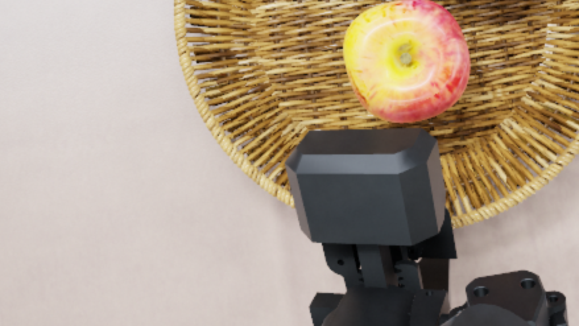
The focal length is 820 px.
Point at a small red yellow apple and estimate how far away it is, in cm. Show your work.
Pixel: (418, 75)
Edges: (388, 2), (427, 118)
Size in the image = √((427 - 388)² + (118 - 2)²) = 122 px
Real size ≈ 6.4 cm
Depth = focal length · real size / size in the image = 820 · 6.4 / 122 = 43.0 cm
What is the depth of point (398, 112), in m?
0.426
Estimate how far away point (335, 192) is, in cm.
33.0
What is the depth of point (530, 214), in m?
0.487
